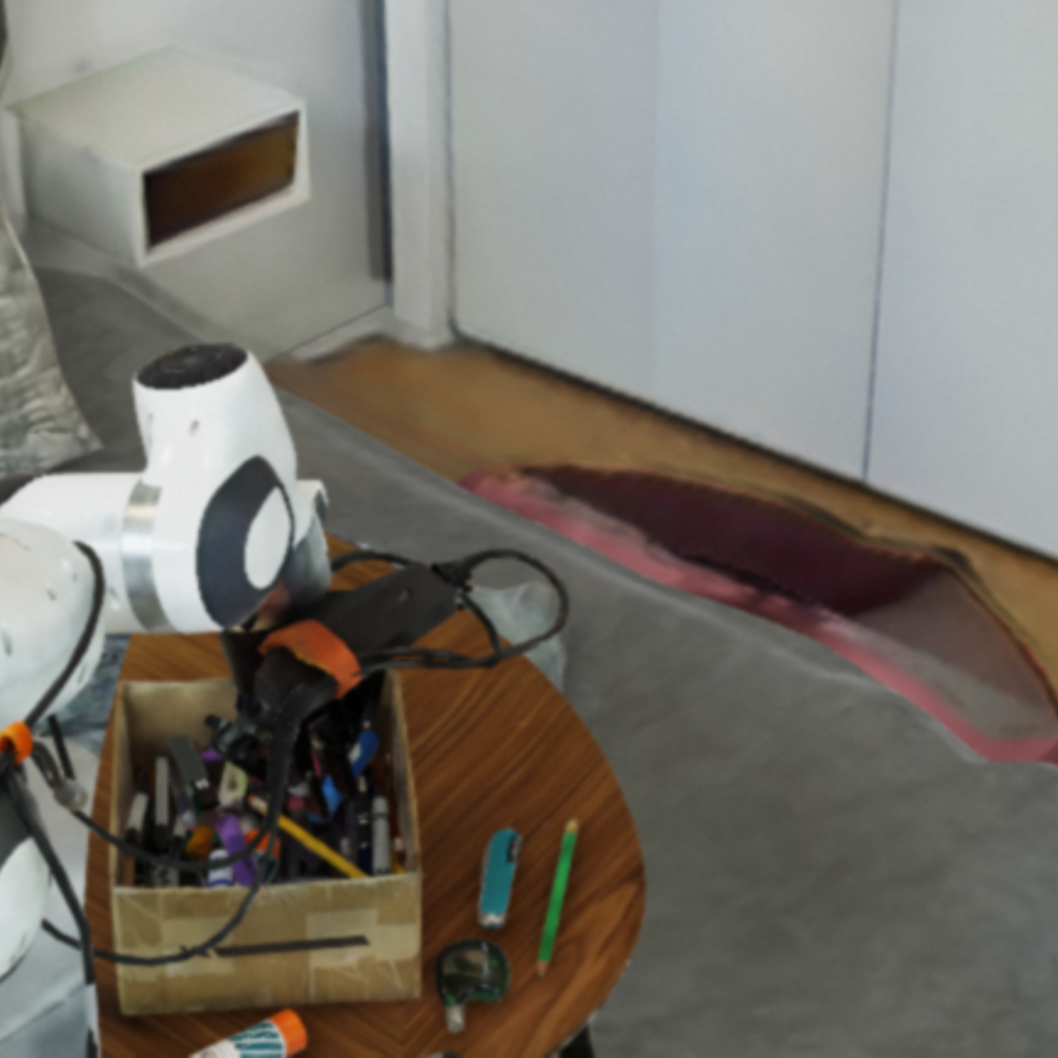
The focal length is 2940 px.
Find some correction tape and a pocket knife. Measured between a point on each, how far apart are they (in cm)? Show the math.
Correction tape: at (456, 961), depth ~ 195.8 cm
Pocket knife: at (505, 863), depth ~ 204.3 cm
Difference across the image ~ 6.5 cm
Depth difference = 204.3 - 195.8 = 8.5 cm
Distance = sqrt(difference across the image**2 + depth difference**2) = sqrt(6.5**2 + 8.5**2) = 10.7 cm
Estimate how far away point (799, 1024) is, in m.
2.626
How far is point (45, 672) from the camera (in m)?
1.450
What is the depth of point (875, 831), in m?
2.826
